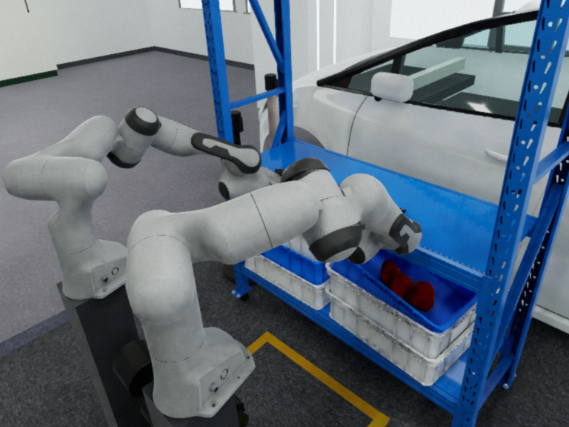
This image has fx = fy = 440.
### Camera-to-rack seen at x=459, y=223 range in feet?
Depth: 4.7ft.

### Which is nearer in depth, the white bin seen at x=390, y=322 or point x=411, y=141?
The white bin seen at x=390, y=322 is closer.

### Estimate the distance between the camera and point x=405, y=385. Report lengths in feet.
Its depth is about 6.2ft.

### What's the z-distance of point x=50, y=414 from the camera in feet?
Roughly 6.0ft.

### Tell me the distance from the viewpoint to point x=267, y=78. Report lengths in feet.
7.5ft.

